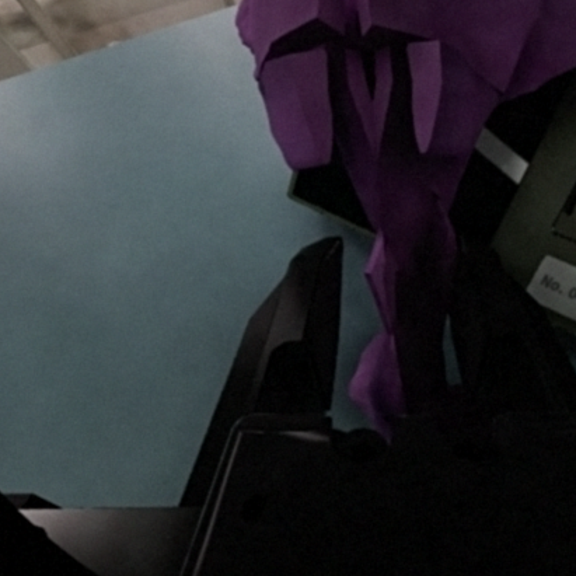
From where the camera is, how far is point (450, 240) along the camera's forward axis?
7.2 centimetres

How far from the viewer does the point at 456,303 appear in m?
0.075

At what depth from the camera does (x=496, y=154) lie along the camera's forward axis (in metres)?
0.096

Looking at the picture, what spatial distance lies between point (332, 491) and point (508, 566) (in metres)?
0.014

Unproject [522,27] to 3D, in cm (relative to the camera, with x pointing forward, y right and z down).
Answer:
(5.5, 4.8, -5.4)

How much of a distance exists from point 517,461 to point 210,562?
0.024 meters

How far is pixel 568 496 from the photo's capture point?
21 mm

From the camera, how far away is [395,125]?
2.35 inches

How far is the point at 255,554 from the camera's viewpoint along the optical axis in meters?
0.026

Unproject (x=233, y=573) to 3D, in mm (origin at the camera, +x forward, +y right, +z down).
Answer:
(25, -3, 20)

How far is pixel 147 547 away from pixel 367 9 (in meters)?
0.079

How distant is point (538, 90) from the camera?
84 mm

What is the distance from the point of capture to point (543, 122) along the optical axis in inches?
3.35

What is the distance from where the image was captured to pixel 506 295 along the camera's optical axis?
5.5 cm

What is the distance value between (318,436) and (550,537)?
20 millimetres

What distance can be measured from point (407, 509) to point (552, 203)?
110 millimetres

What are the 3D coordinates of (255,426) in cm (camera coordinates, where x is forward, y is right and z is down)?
(3.4, -0.2, 1.3)
